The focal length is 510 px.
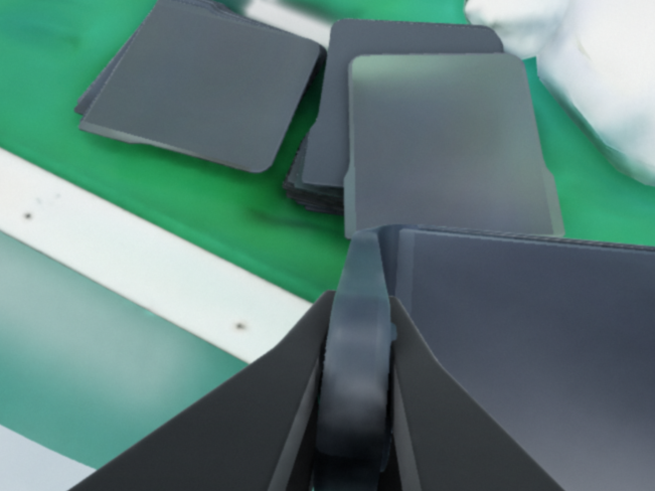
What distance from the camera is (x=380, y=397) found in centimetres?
8.1

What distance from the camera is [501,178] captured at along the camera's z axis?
32.4cm

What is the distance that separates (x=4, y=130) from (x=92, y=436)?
25.7 centimetres

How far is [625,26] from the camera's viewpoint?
37.3 centimetres

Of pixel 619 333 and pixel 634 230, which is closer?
pixel 619 333

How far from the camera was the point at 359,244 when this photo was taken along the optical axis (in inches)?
6.57

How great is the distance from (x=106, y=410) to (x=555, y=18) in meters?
0.441

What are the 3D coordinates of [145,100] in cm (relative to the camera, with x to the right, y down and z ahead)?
(-13.5, -10.8, 38.1)

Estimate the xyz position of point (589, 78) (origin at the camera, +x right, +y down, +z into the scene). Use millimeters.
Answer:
(201, -128, 382)

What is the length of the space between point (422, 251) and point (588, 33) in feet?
0.927

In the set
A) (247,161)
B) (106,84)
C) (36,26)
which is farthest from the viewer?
(36,26)

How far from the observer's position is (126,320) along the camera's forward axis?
34.4 cm

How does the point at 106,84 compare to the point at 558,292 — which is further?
the point at 106,84

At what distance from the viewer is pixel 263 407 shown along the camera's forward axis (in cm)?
6.7

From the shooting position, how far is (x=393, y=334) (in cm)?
9.3

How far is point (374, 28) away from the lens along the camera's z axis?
14.91 inches

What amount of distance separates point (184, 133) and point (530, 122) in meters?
0.242
